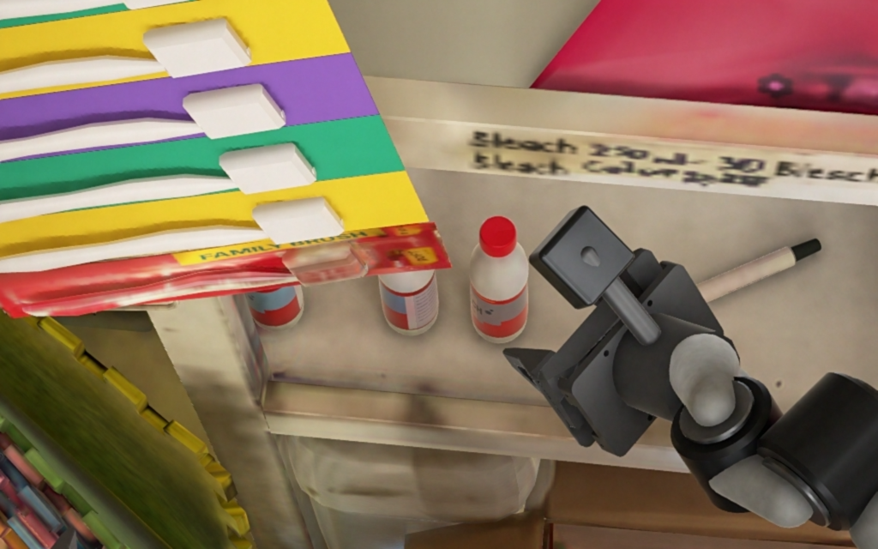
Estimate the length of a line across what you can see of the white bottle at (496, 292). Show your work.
Actual span: about 4.0 cm
Edges: (470, 292), (528, 292)
Span in pixels = 528 - 470 = 58 px
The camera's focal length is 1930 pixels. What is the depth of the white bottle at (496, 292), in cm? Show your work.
Depth = focal length * actual span / span in pixels = 1930 * 4.0 / 58 = 133.1 cm
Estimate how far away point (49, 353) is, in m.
1.34
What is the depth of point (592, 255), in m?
1.05
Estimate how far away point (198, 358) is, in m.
1.28
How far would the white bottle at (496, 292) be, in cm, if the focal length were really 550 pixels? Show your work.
Depth = focal length * actual span / span in pixels = 550 * 4.0 / 58 = 37.9 cm
